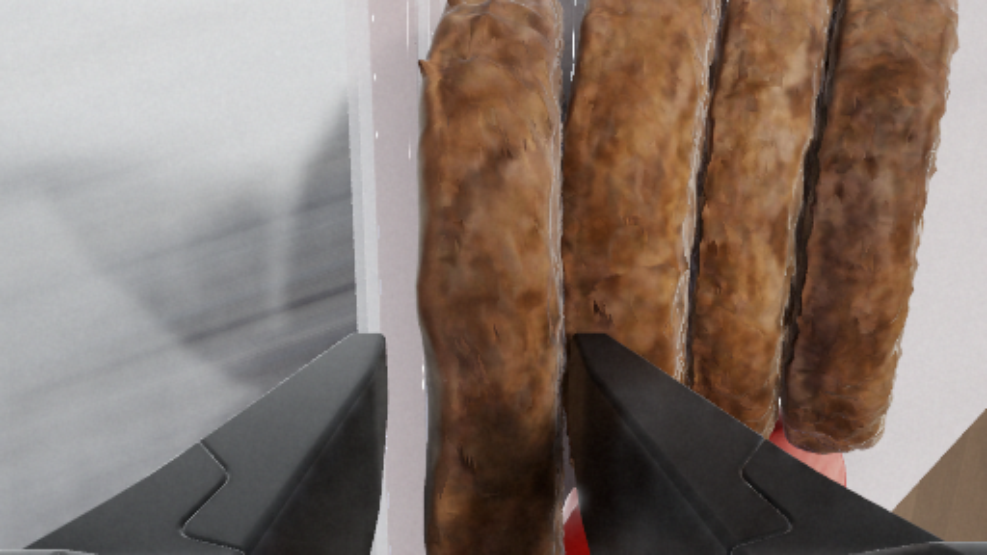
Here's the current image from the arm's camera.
Estimate how much forward motion is left before the fingertips come level with the spot at pixel (153,89). Round it.
0.05 metres more.
Up or down in my own frame, to aim at the spot at pixel (768,382)?
It has to go down to point at the spot at pixel (768,382).
Looking down the gripper's axis, how far ahead of the tips is the spot at pixel (768,382)? Round it.
Roughly 0.02 metres.
Shift needed to aim at the spot at pixel (240,201), excluding any forward motion? Round it.
Roughly 0.04 metres left and 0.00 metres up.
Where do I need to move, side to side and up and down, to be pointing at the spot at pixel (153,89)? Round it.
About 0.05 metres left and 0.02 metres up.
